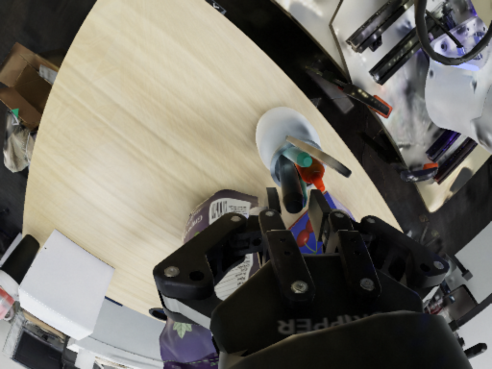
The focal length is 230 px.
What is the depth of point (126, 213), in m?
0.350
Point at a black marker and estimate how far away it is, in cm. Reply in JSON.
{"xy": [293, 206], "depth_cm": 16.9}
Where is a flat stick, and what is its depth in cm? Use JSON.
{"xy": [299, 144], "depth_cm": 15.8}
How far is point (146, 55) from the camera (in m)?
0.222
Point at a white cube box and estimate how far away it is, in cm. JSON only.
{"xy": [58, 294], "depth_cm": 29.6}
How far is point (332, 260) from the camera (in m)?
0.091
